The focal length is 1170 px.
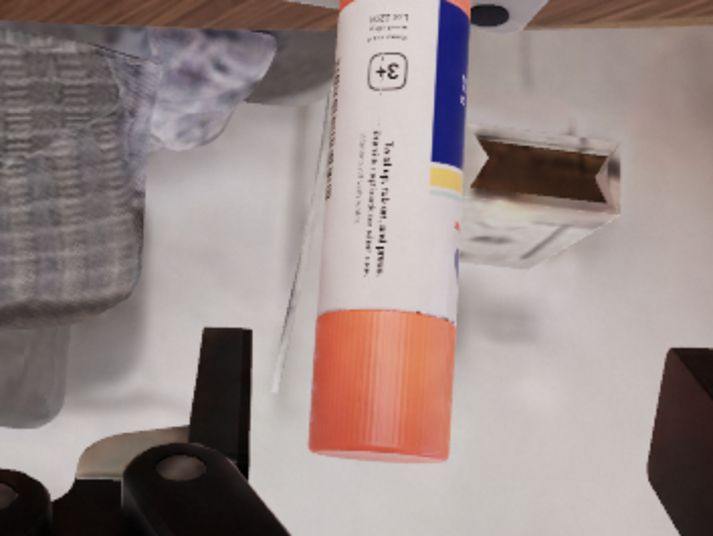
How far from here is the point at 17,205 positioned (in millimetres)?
1498

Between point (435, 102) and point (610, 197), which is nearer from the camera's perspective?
point (435, 102)

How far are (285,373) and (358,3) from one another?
193.8cm

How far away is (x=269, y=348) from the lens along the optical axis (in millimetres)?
2151

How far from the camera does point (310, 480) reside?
2.11 m

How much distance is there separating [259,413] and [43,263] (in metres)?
0.66

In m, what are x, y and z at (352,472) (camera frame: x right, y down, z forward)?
(-0.008, 0.371, 2.132)

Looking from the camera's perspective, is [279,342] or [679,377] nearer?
[679,377]

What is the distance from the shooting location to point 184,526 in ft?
0.35

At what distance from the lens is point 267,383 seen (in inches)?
84.10

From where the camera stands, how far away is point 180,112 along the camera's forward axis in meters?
1.75

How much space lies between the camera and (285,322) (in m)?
2.14

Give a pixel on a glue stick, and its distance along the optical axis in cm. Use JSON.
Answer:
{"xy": [384, 114], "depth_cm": 22.1}

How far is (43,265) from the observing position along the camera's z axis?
1.57 m

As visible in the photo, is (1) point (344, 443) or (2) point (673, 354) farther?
(1) point (344, 443)

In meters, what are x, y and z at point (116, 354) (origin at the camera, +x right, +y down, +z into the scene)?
(-0.432, 0.156, 2.089)

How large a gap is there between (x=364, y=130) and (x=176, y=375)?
1.92 metres

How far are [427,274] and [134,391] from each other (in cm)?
192.3
